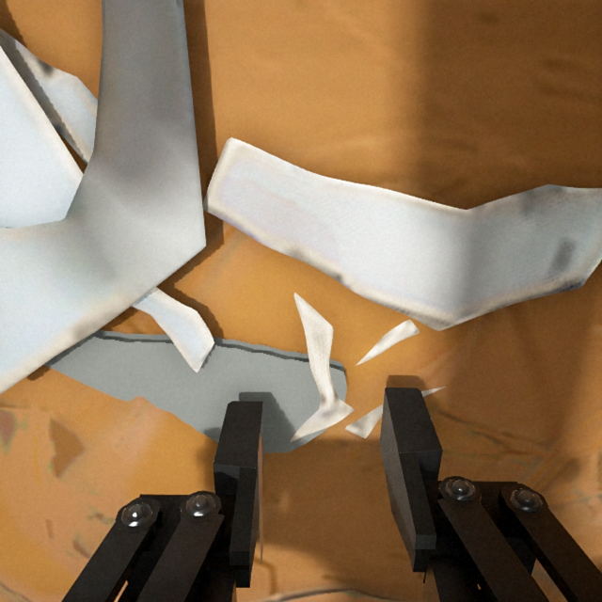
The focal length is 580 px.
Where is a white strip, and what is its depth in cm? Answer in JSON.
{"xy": [334, 231], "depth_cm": 10.7}
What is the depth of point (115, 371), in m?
0.126
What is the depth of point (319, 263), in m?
0.110
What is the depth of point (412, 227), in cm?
10.6
